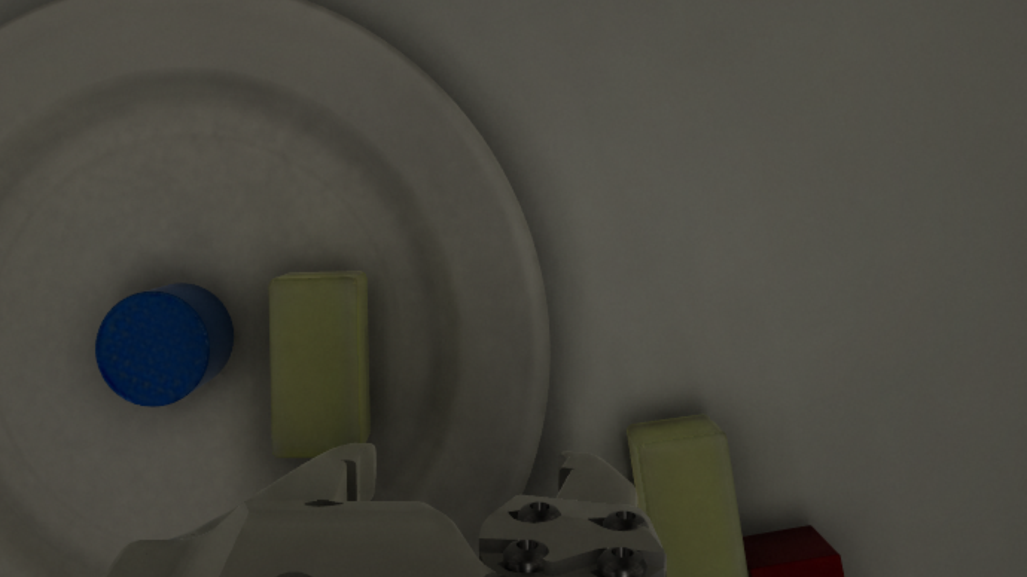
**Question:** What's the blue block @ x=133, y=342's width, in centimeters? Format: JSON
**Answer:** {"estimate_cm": 3.2}

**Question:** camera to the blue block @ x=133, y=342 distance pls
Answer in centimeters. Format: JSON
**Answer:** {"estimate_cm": 21.9}

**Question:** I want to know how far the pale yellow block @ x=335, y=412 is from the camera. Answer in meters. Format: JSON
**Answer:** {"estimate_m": 0.219}

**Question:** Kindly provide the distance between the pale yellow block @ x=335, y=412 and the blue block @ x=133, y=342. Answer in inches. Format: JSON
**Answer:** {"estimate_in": 1.9}

